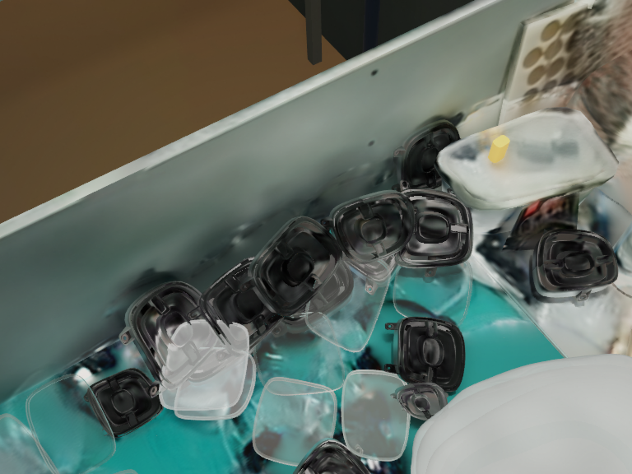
### depth of the black housing at (597, 266)
984mm

### depth of the milky container at (490, 162)
1011mm

### depth of the spot at (626, 141)
1022mm

### depth of the spot at (542, 197)
977mm

### depth of the spot at (504, 146)
977mm

### depth of the spot at (583, 108)
1078mm

